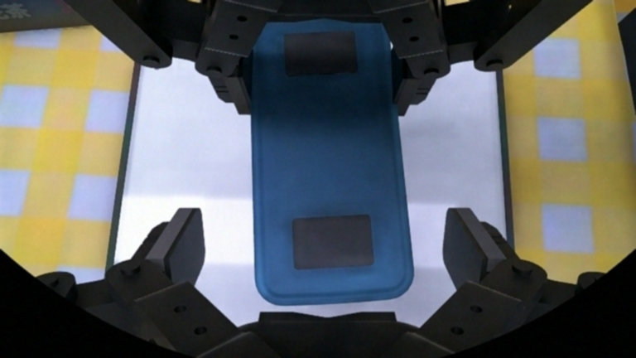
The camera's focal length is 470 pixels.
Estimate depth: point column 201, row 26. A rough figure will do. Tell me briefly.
15 cm, roughly.

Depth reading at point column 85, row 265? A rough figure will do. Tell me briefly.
It's 27 cm away.

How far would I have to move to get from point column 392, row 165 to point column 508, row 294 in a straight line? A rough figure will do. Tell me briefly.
That's roughly 7 cm.

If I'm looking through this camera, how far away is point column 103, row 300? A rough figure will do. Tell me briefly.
It's about 12 cm away.

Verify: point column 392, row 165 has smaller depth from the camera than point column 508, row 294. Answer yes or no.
no

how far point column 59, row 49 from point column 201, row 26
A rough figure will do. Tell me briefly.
Roughly 21 cm in a straight line.

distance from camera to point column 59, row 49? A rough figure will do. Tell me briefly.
30 cm, roughly.

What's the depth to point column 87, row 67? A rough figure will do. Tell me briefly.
Maybe 30 cm.

